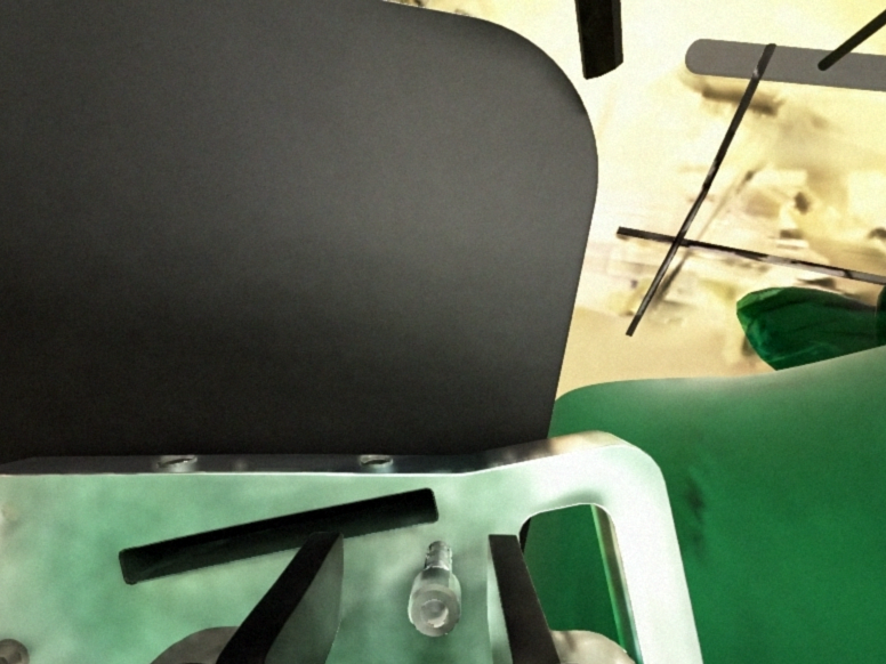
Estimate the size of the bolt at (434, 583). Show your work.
Actual span ≈ 2.5 cm
Opposite edges: (434, 542), (434, 636)
Span in the image = 636 - 542 = 94 px
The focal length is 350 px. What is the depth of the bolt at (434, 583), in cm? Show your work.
Distance from the camera = focal length · actual span / span in the image = 350 · 2.5 / 94 = 9.3 cm
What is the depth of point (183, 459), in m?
0.119
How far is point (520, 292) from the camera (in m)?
0.124
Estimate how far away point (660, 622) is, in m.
0.105
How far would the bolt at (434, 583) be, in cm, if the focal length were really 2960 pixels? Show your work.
Distance from the camera = focal length · actual span / span in the image = 2960 · 2.5 / 94 = 78.7 cm
